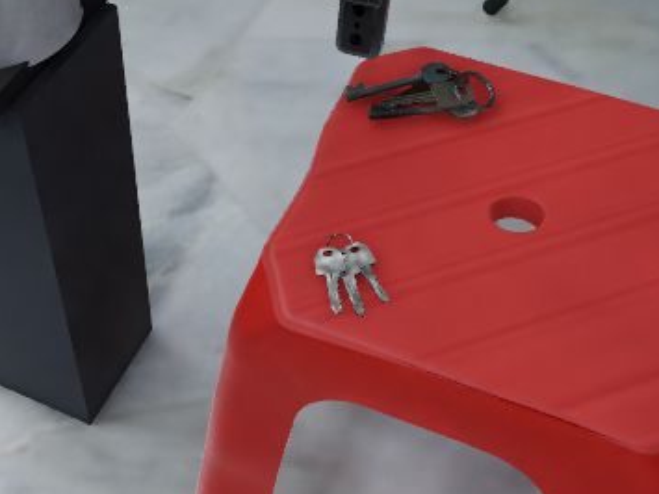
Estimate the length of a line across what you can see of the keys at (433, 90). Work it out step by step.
Actual size ~ 10.0 cm
Opposite edges: (347, 92), (493, 89)
Apparent size = sqrt((493 - 347)**2 + (92 - 89)**2) = 146 px
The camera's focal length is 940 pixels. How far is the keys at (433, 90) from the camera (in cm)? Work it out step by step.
Distance = focal length * actual size / apparent size = 940 * 10.0 / 146 = 64.4 cm
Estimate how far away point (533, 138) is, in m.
0.629
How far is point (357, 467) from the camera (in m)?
0.972
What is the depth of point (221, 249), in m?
1.160
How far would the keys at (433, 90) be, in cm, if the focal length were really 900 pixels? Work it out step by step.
Distance = focal length * actual size / apparent size = 900 * 10.0 / 146 = 61.6 cm
